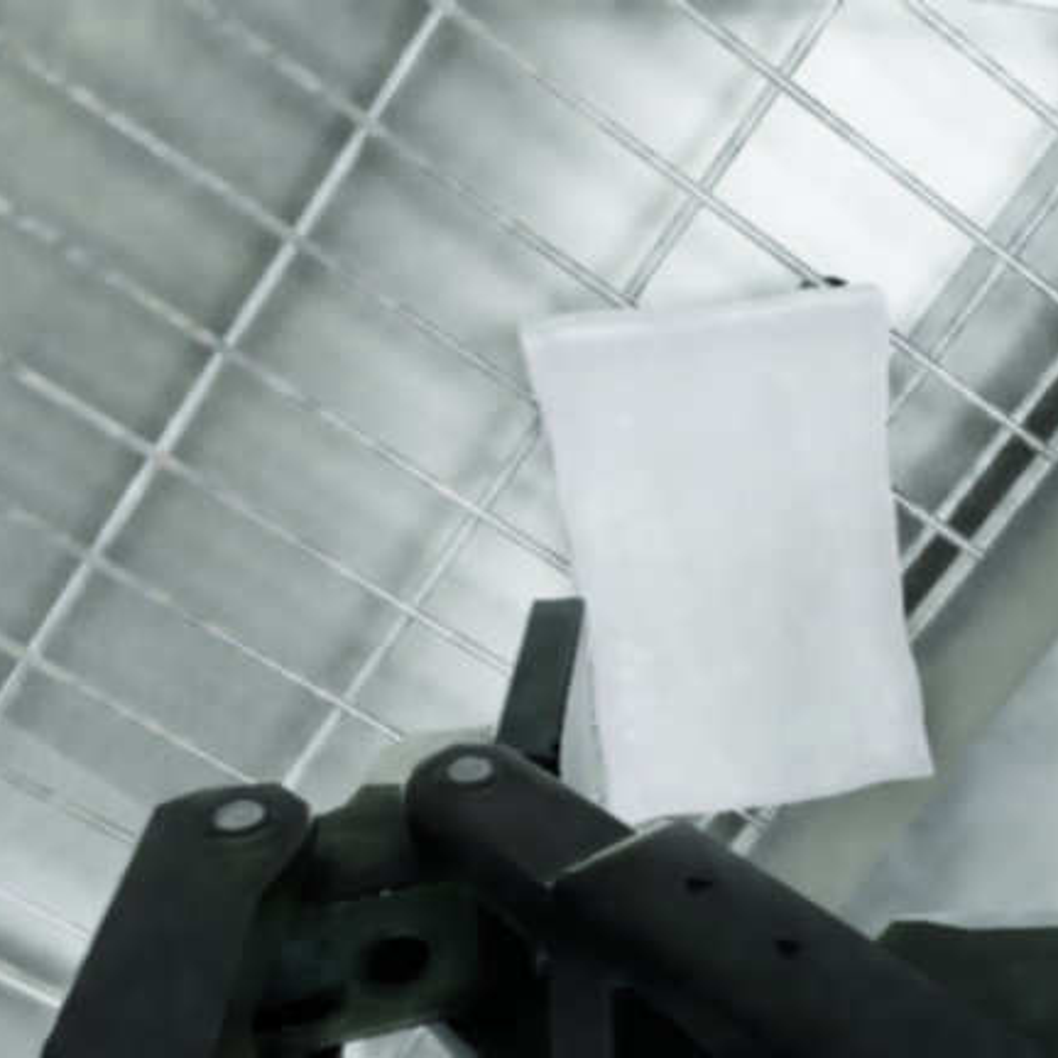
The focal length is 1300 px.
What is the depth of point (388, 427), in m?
0.30
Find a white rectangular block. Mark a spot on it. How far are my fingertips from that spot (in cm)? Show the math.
Where the fingertips would meet: at (913, 616), depth ≈ 17.2 cm
White rectangular block: at (662, 483), depth ≈ 25.7 cm
Forward = object depth − fingertip depth = 25.7 − 17.2 = 8.5 cm
Right of the fingertips ≈ -3.5 cm
Down from the fingertips ≈ -2.1 cm
Distance = √(forward² + right² + down²) = √(8.5² + (-3.5)² + (-2.1)²) = 9.4 cm
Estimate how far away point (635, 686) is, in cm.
26.7
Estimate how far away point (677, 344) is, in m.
0.25
